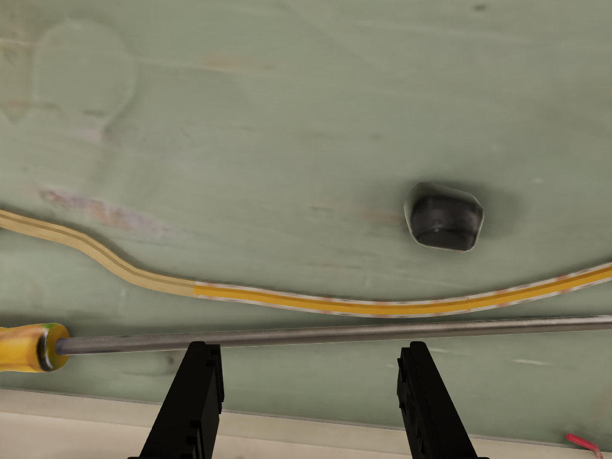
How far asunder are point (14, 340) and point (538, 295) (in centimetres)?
21.9

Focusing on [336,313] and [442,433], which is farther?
[336,313]

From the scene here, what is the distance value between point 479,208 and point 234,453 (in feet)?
0.521

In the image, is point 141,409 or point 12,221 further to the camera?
point 141,409

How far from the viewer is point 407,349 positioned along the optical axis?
0.118m

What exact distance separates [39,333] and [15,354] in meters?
0.013

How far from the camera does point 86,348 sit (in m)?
0.216

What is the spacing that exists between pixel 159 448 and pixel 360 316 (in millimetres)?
131

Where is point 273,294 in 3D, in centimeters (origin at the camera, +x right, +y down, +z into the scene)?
(-1.4, 2.7, 21.1)

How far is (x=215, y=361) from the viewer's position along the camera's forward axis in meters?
0.114

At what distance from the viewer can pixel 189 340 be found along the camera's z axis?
21.3 cm

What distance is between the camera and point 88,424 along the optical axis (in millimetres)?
234

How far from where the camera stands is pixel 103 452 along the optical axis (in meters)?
0.242

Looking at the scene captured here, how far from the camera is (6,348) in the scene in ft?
0.695

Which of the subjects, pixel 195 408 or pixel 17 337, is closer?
pixel 195 408

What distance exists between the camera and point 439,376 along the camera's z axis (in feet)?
0.358

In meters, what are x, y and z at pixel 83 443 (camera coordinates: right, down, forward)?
(-0.107, 0.103, 0.240)
